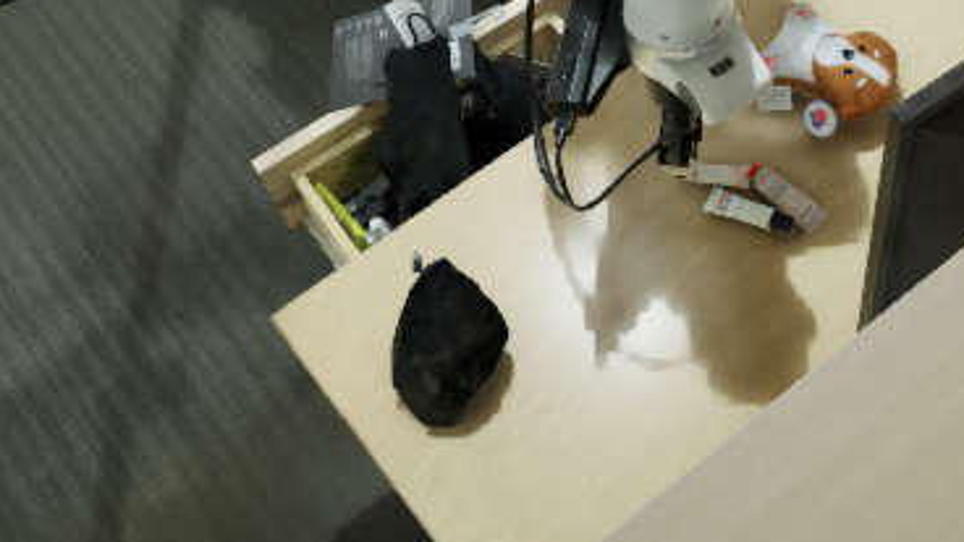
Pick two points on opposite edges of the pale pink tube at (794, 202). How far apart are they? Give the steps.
Actual size ≈ 7.3 cm
Opposite edges: (759, 171), (819, 224)
Apparent size = √((819 - 759)² + (224 - 171)²) = 80 px
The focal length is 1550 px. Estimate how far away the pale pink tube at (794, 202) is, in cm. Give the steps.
Distance from the camera = focal length · actual size / apparent size = 1550 · 7.3 / 80 = 141.4 cm
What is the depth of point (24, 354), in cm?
218.4
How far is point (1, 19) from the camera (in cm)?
249.6
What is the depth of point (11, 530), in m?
2.05
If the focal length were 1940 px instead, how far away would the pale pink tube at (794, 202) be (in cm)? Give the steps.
Distance from the camera = focal length · actual size / apparent size = 1940 · 7.3 / 80 = 177.0 cm
